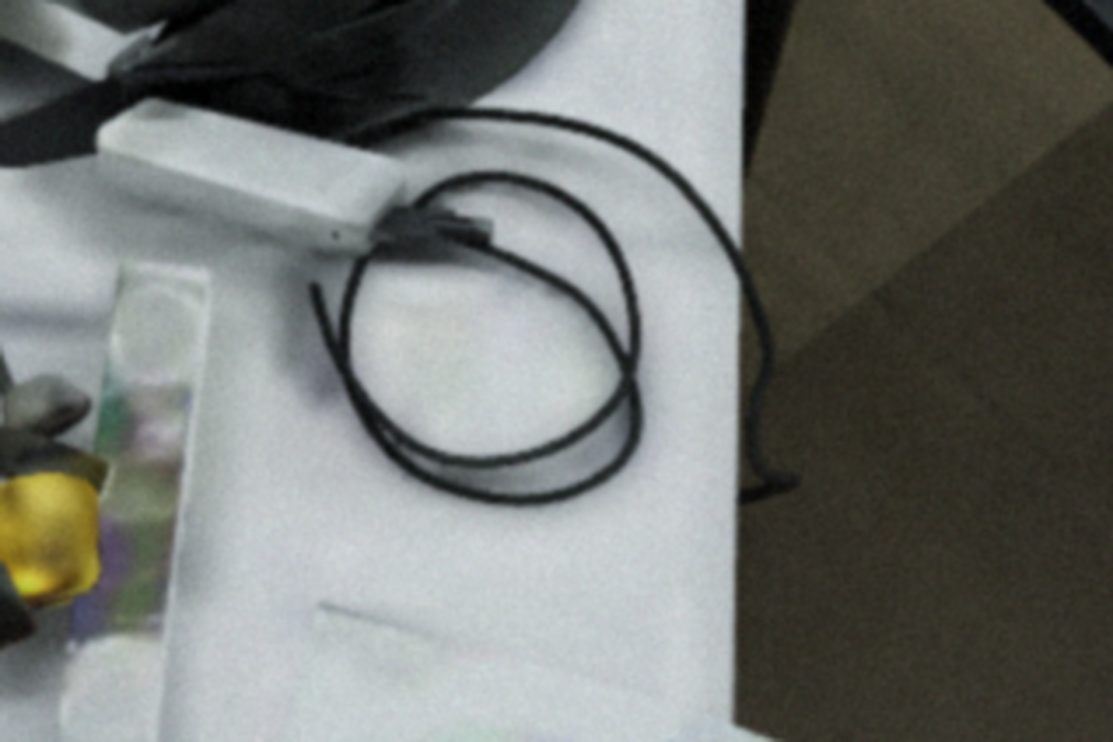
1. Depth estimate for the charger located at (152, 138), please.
Approximately 123cm.
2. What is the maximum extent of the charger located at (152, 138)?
around 13cm
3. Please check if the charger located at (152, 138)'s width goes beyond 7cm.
no
